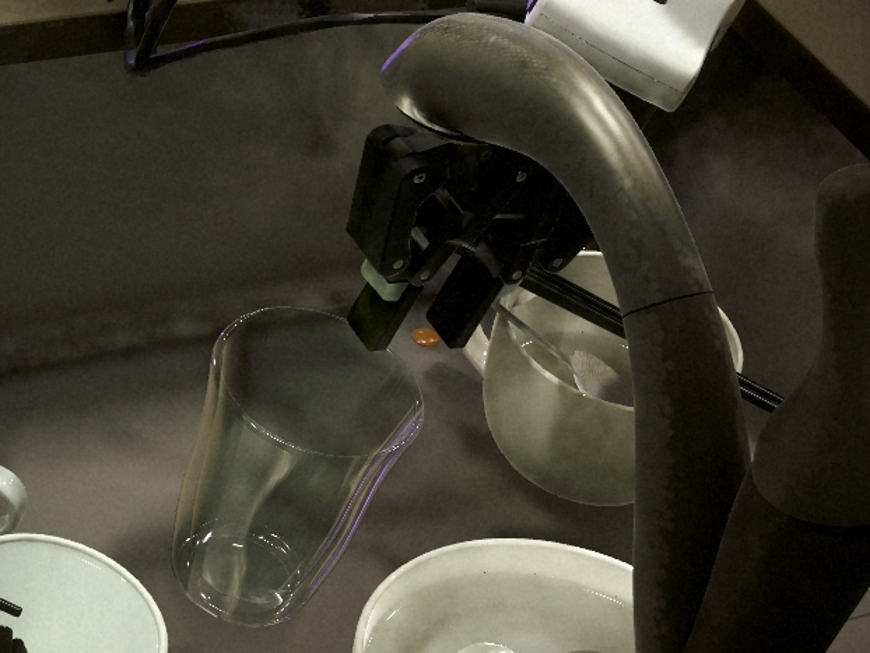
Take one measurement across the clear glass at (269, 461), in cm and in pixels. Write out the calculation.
Physical size ≈ 7.7 cm
Edges: (200, 418), (362, 518)
Size in pixels = √((362 - 200)² + (518 - 418)²) = 190 px
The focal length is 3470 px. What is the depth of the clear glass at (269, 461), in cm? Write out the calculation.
Depth = focal length · physical size / size in pixels = 3470 · 7.7 / 190 = 140.6 cm
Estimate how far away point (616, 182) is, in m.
1.078
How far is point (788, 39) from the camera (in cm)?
154.5
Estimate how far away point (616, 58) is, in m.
1.228
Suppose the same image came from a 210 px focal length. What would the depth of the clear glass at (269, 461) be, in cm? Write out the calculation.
Depth = focal length · physical size / size in pixels = 210 · 7.7 / 190 = 8.5 cm
